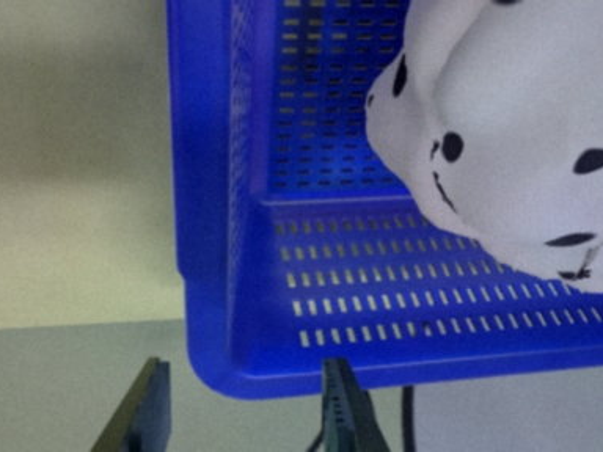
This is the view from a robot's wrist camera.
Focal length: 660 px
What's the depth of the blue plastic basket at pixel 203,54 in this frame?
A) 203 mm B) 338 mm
A
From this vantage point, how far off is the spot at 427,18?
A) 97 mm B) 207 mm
B
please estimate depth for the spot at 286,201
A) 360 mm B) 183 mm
A
